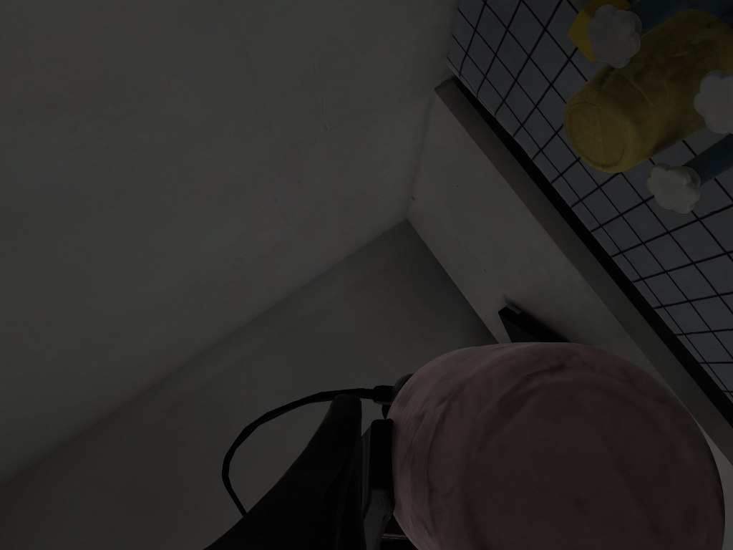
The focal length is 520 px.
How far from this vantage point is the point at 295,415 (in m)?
1.24

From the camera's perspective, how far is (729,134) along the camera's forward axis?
29.9 cm

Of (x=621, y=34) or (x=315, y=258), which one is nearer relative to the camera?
(x=621, y=34)

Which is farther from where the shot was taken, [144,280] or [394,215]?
[394,215]

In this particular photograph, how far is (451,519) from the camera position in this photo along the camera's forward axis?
3.82 inches

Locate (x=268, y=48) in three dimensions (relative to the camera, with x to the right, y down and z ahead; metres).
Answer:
(-0.092, -0.212, 0.488)

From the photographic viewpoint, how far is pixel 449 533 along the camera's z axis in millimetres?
97

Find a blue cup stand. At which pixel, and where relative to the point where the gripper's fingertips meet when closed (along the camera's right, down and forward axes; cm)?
(711,162), offset (14.8, -9.7, 17.7)

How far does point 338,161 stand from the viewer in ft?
2.62

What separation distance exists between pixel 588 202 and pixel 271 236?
0.51m

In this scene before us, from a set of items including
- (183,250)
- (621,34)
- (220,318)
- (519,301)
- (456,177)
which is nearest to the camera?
(621,34)

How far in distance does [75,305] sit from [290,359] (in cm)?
63.8

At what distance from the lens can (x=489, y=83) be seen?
66.0 cm

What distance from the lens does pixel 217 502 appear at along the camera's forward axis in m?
1.20

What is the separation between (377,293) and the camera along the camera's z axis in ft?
4.28

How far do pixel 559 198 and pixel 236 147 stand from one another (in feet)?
3.29

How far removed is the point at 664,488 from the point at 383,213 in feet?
3.60

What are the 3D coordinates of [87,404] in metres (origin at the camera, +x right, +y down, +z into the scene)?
(-0.576, 0.267, 1.077)
